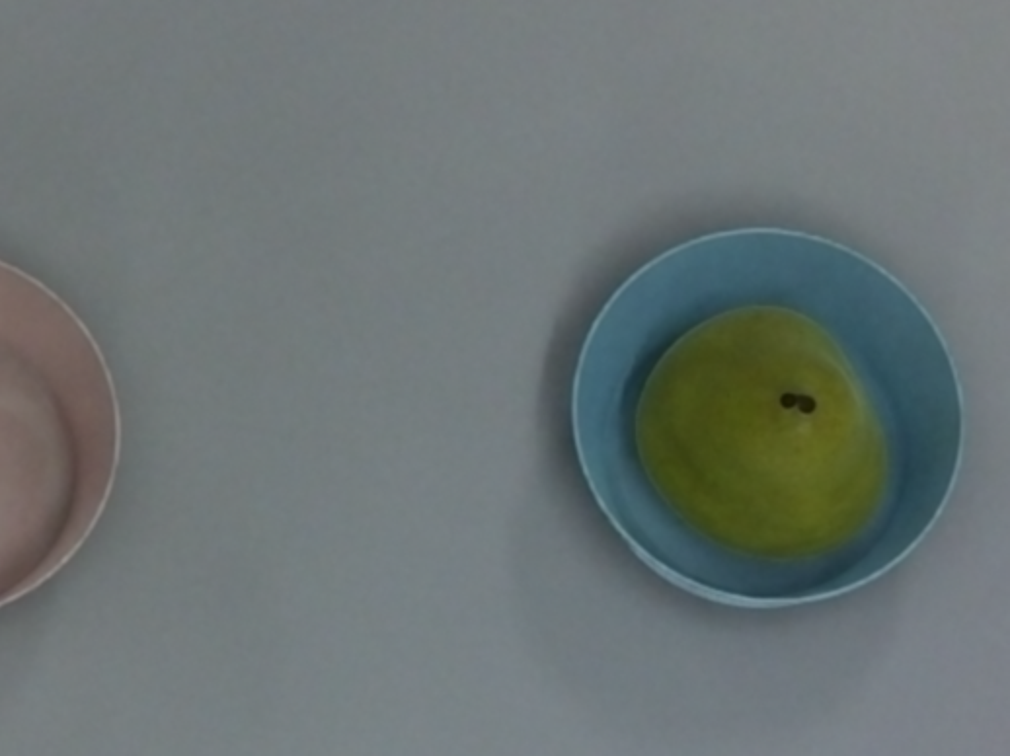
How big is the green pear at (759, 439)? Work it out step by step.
Actual size ~ 7.8 cm
Edges: (701, 323), (817, 555)
Size in the image = sqrt((817 - 701)**2 + (555 - 323)**2) = 259 px
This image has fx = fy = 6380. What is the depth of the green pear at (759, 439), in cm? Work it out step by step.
Distance = focal length * actual size / size in the image = 6380 * 7.8 / 259 = 192.1 cm
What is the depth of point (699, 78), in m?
2.01
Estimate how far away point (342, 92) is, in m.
2.01
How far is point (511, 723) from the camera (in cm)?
194.4
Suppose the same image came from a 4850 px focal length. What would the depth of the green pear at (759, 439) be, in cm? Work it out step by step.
Distance = focal length * actual size / size in the image = 4850 * 7.8 / 259 = 146.1 cm
